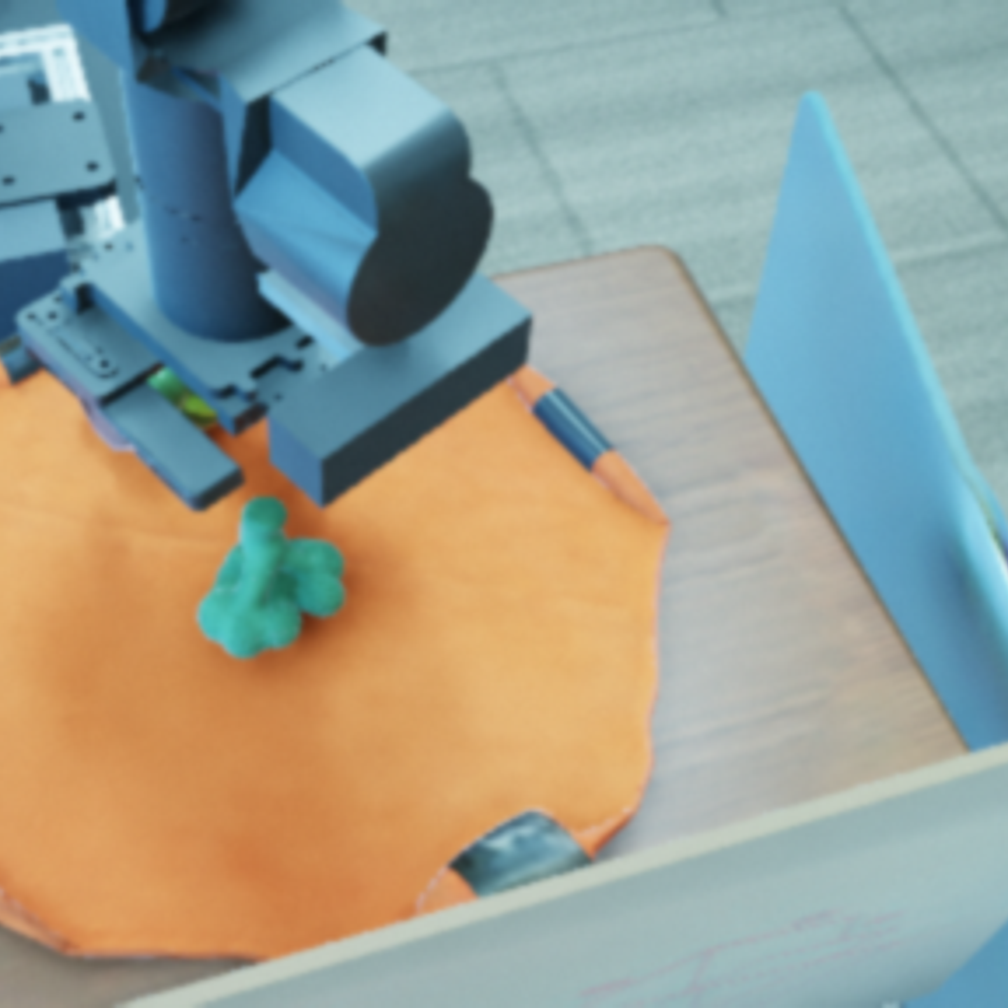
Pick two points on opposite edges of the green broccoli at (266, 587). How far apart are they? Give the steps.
Real size: about 5.3 cm
Opposite edges: (218, 643), (308, 539)
Apparent size = sqrt((308 - 218)^2 + (643 - 539)^2) = 138 px
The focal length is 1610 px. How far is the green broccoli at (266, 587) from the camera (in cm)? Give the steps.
Distance = focal length * real size / apparent size = 1610 * 5.3 / 138 = 61.8 cm
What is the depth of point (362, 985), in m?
0.389
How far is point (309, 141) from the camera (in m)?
0.432
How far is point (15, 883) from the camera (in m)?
0.548
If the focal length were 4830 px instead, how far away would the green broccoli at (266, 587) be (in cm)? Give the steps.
Distance = focal length * real size / apparent size = 4830 * 5.3 / 138 = 185.5 cm
